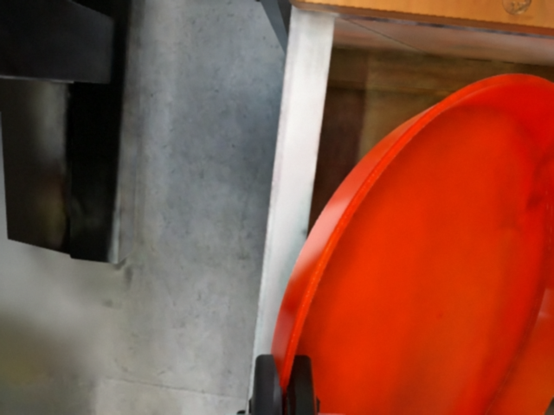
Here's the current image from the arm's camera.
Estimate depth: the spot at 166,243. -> About 75.7 centimetres.
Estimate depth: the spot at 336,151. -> About 23.6 centimetres.
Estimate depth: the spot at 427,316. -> About 19.7 centimetres.
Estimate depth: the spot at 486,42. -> About 16.8 centimetres.
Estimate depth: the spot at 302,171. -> About 16.0 centimetres.
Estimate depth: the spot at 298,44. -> About 15.2 centimetres.
